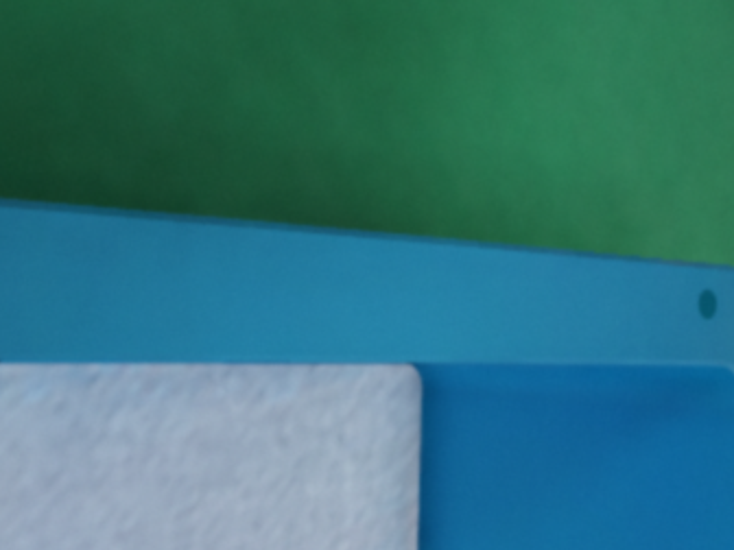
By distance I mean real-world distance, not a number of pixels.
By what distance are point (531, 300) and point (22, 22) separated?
0.459 ft

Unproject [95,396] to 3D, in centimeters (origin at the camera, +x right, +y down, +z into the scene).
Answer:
(-5.7, 2.5, 27.4)

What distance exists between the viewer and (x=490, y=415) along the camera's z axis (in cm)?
32.0

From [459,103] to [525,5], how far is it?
43 mm

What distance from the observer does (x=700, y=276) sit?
25.6 cm

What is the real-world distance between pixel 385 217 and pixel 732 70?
17.8 cm

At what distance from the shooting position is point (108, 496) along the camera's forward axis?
27.6 cm

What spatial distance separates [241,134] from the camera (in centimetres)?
33.2

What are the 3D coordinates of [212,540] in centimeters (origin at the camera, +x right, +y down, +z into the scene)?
(-3.4, 5.9, 29.3)

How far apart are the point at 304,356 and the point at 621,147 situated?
0.860ft

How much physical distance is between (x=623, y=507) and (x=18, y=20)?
17.2 cm

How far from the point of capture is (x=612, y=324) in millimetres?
239

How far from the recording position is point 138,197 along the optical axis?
1.026ft

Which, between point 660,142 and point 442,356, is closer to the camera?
point 442,356

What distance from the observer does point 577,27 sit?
417 mm

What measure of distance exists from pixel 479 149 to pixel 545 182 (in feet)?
0.099

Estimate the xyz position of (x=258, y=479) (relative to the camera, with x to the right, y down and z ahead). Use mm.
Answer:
(-25, 47, 302)

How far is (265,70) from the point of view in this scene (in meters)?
0.337

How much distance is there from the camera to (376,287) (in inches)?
7.93
